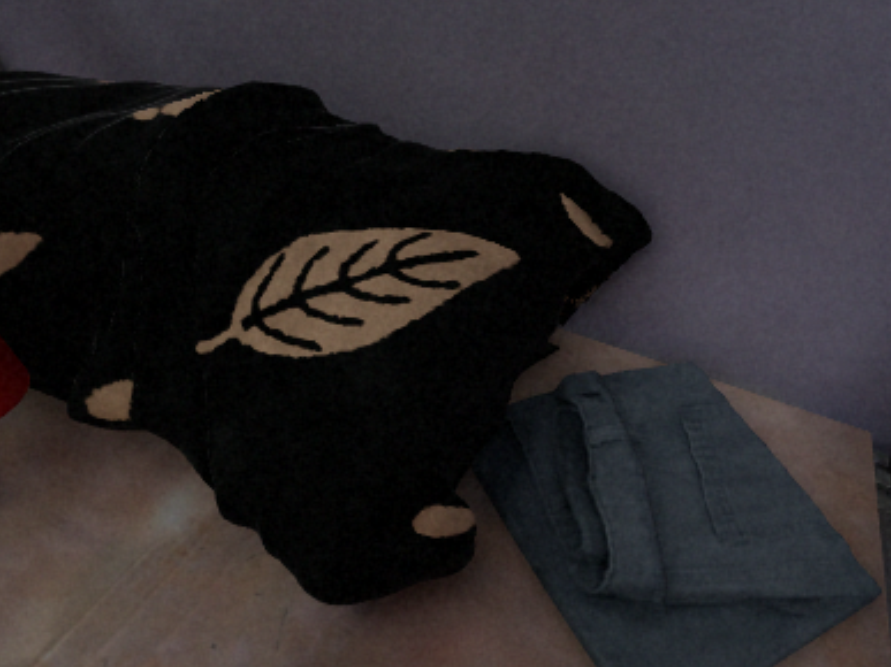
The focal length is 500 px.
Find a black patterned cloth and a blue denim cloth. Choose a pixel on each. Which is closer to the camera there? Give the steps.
Black patterned cloth: at (341, 286), depth ~ 29.7 cm
Blue denim cloth: at (659, 534), depth ~ 35.6 cm
Comparison: 29.7 < 35.6
Closer to the camera: black patterned cloth
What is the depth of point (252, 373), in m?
0.292
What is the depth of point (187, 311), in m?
0.305
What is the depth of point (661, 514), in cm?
36.7
